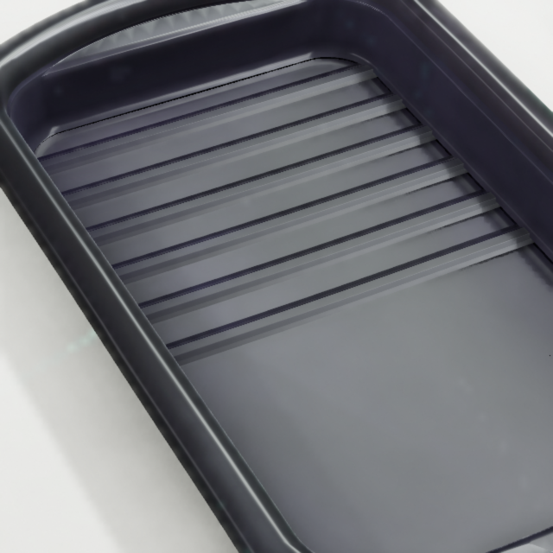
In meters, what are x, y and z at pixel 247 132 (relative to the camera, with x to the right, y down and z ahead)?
(-0.009, -0.044, 0.563)

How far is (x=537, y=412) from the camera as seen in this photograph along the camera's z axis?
0.481 metres

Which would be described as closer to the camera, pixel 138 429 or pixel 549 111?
pixel 138 429

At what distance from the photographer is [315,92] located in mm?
578

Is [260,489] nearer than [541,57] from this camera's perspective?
Yes

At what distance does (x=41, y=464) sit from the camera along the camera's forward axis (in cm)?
46.6

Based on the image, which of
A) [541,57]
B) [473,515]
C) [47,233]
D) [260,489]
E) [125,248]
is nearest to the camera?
[260,489]

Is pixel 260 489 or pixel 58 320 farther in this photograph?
pixel 58 320

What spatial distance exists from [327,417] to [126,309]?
5.9 centimetres

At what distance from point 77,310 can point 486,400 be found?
4.48 inches

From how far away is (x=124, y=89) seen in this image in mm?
565

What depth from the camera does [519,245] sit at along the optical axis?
0.528 meters

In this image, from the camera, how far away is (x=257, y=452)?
1.536 ft

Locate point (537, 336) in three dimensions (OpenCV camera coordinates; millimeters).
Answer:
(71, 16, 502)

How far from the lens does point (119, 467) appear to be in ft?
1.529

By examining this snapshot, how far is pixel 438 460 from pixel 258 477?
0.150 feet

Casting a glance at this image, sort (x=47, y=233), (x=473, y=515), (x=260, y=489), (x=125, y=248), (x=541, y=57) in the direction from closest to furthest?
1. (x=260, y=489)
2. (x=473, y=515)
3. (x=47, y=233)
4. (x=125, y=248)
5. (x=541, y=57)

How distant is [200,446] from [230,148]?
0.480ft

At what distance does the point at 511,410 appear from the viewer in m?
0.481

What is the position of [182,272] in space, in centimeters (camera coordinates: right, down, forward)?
(-2.6, -0.1, 51.6)

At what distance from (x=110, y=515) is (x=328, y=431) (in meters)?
0.060

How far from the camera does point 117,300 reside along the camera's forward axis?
466mm

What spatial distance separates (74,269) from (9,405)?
40mm
